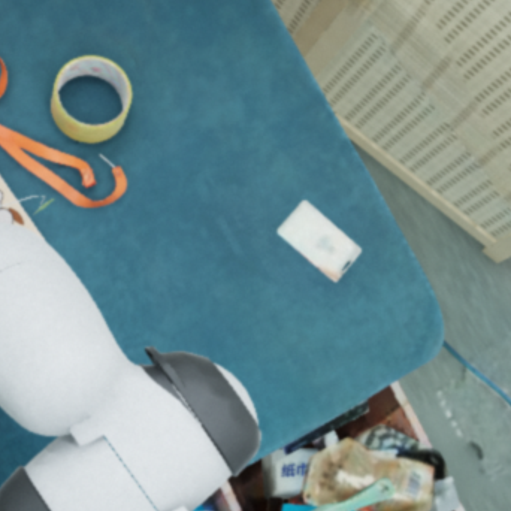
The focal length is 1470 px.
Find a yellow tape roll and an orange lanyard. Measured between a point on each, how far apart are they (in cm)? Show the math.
Yellow tape roll: pixel (72, 67), depth ≈ 171.5 cm
Orange lanyard: pixel (0, 133), depth ≈ 171.4 cm
Offset in the image plane ≈ 11.4 cm
Depth offset = 171.5 - 171.4 = 0.1 cm
Straight-line distance = √(offset in the image plane² + depth offset²) = √(11.4² + 0.1²) = 11.4 cm
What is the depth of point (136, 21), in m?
1.788
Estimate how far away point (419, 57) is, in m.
2.233
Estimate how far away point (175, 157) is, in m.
1.760
